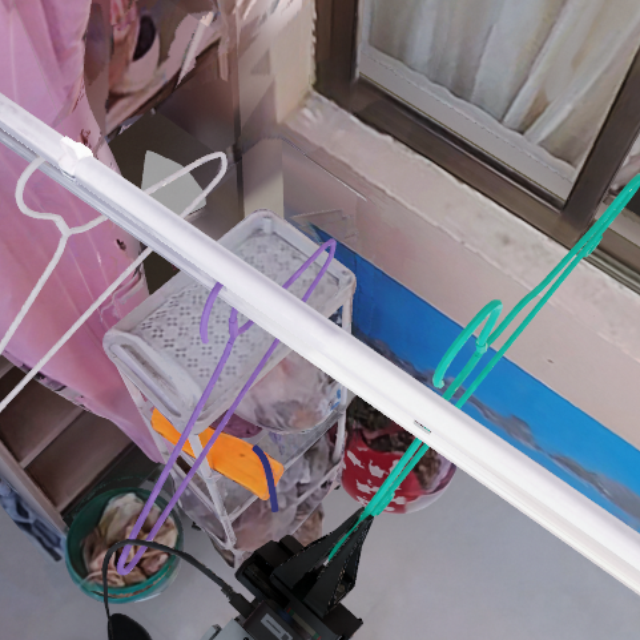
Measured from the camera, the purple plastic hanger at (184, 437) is 739 millimetres away.
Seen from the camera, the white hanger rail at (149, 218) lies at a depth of 618 millimetres.
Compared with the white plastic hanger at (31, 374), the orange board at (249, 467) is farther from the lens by 505 millimetres.
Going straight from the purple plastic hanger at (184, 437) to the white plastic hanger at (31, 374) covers 229 millimetres.
